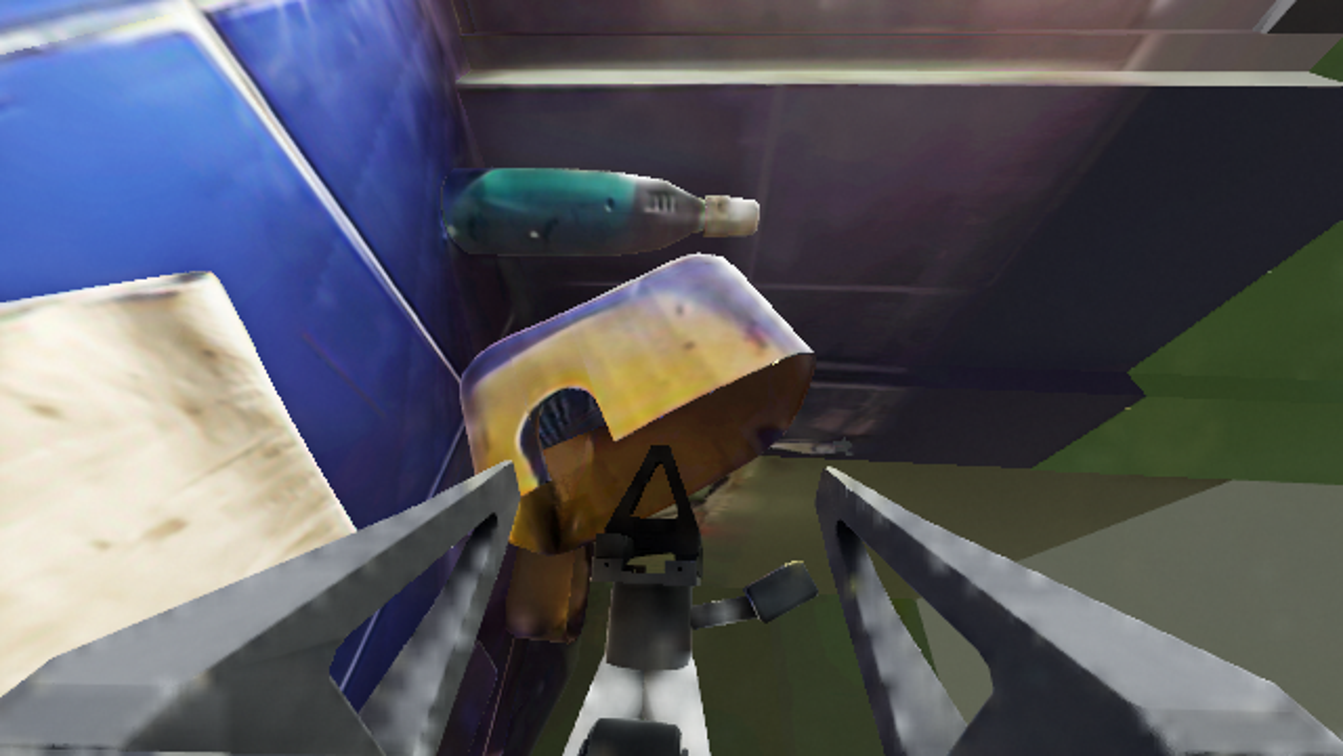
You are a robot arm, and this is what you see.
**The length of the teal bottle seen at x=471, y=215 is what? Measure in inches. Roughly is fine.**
9 inches

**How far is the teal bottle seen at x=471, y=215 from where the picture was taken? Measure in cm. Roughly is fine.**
34 centimeters

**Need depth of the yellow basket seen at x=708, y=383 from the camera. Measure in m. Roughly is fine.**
0.18 meters

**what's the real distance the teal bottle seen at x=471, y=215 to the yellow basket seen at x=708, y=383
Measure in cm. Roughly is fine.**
28 centimeters

